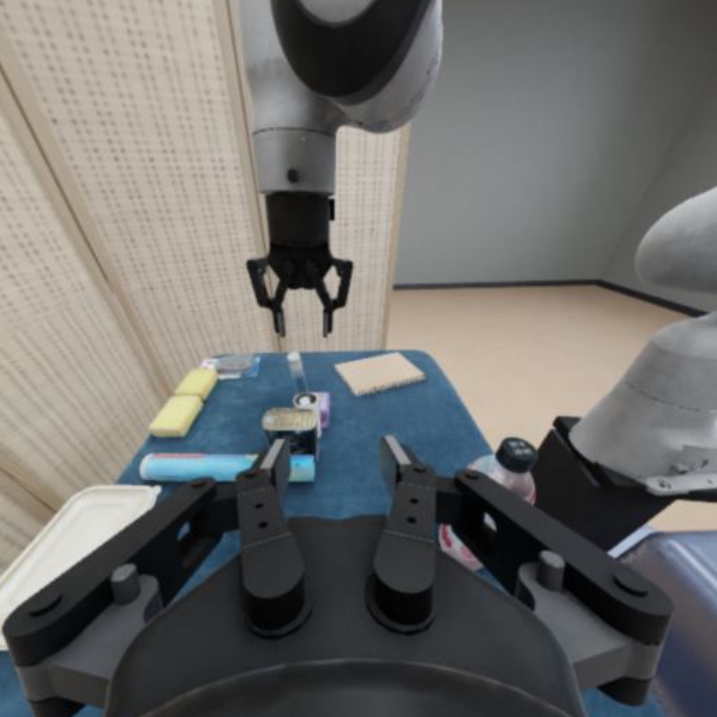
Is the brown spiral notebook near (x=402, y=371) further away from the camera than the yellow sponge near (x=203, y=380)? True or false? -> True
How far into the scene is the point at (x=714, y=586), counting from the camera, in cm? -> I'd say 33.4 cm.
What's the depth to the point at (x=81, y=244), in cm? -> That's 73.4 cm.
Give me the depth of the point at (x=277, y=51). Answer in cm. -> Close to 25.7 cm.
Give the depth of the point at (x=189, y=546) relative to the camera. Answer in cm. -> 8.1 cm.
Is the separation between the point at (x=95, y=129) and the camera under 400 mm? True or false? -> False
